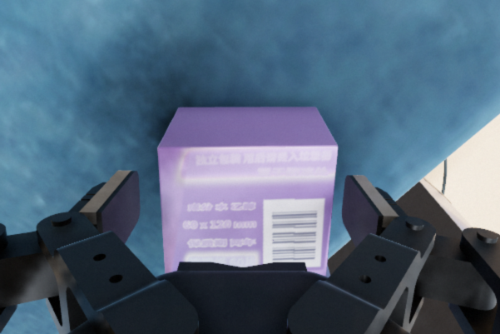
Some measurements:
- Relative to the gripper, how far over to the left or right is the spot at pixel (223, 82)? Report lengths in millimetres. Digits only. Positive means right.
= -9
- Measure how far the spot at pixel (223, 82) sits above or below the gripper's centerline in the wrist view. Report lengths in millimetres. Digits only. Count up as positive.
= 43
- Advance the TCP 10mm along its approach direction: would it remain short of the spot at pixel (223, 82)? Reply YES or NO.
= YES.
